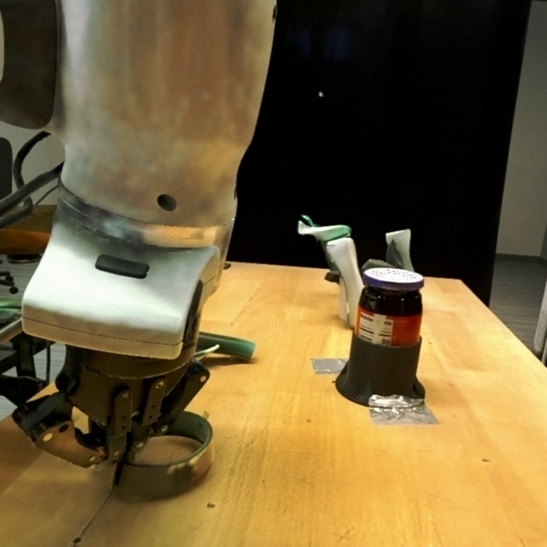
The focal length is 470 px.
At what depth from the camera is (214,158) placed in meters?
0.225

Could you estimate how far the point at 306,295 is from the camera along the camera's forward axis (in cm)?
90.2

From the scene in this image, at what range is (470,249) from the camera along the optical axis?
3.535ft

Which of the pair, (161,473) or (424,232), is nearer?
(161,473)

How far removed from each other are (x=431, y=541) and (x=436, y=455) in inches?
4.22

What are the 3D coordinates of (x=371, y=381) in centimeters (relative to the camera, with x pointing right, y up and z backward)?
(10.6, -11.8, -49.0)

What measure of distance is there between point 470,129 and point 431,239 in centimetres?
25.2

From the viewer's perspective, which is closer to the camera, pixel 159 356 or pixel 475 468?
pixel 159 356

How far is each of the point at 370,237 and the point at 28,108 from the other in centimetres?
96.3

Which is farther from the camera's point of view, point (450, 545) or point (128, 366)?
point (450, 545)

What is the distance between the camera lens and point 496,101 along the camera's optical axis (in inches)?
39.68

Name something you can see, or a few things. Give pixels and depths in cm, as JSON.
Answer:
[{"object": "tape roll", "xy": [176, 475], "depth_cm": 34.6}, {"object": "container", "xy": [395, 320], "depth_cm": 47.3}, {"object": "black round holder", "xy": [361, 375], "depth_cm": 49.8}]

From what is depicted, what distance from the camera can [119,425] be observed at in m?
0.309

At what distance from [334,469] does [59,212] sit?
284 mm

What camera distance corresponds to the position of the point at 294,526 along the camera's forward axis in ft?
1.045

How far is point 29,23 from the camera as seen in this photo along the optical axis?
8.51 inches

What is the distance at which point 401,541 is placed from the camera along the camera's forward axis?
302mm

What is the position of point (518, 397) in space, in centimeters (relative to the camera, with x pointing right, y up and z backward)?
(28.7, -14.5, -51.1)
